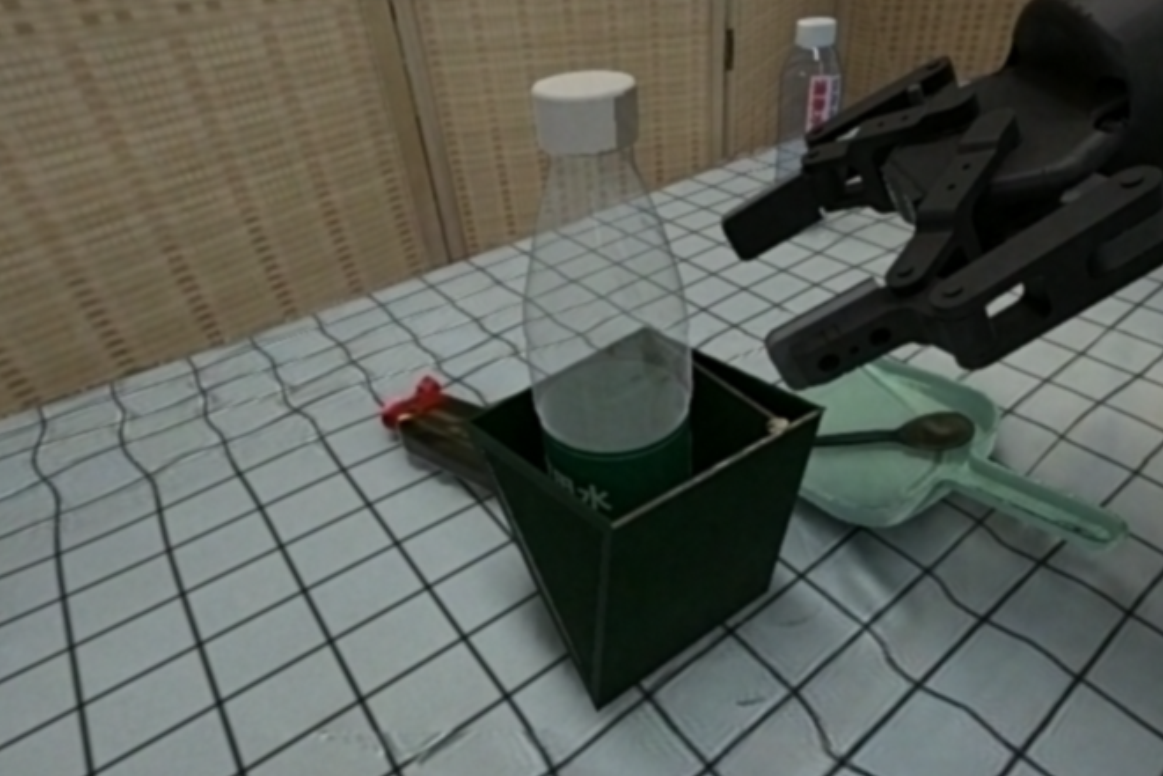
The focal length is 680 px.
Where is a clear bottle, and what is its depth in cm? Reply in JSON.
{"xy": [588, 280], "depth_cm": 21.4}
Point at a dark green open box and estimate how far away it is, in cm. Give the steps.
Position in the image: (720, 521)
Endpoints: (526, 567), (819, 424)
Size in the image = sqrt((819 - 526)**2 + (567 - 424)**2) = 326 px
Real size ~ 13.2 cm
Distance = focal length * real size / size in the image = 680 * 13.2 / 326 = 27.5 cm
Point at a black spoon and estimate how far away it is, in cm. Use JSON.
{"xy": [945, 423], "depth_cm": 41.0}
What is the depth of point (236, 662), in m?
0.318
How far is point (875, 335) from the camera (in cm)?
20.3
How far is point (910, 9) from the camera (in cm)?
128.4
